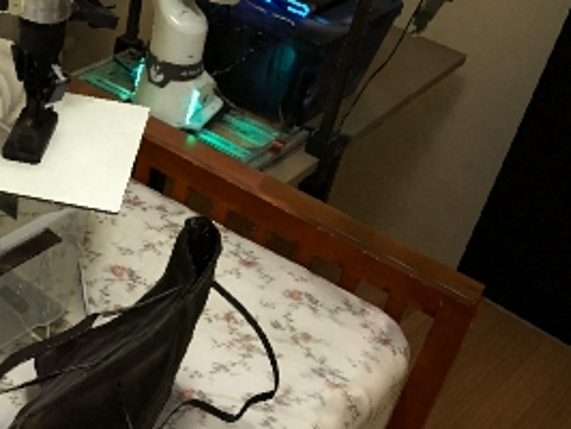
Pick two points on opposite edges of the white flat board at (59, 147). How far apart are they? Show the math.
Physical span ≈ 20.3 cm
Edges: (6, 137), (135, 162)
Span in the image = √((135 - 6)² + (162 - 137)²) = 131 px
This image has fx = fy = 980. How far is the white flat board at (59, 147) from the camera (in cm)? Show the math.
Distance from the camera = focal length · physical span / span in the image = 980 · 20.3 / 131 = 151.9 cm
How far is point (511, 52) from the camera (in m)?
2.934
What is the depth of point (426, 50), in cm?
278.6
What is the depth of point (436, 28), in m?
3.067
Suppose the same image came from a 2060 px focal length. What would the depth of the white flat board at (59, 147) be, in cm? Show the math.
Distance from the camera = focal length · physical span / span in the image = 2060 · 20.3 / 131 = 319.2 cm
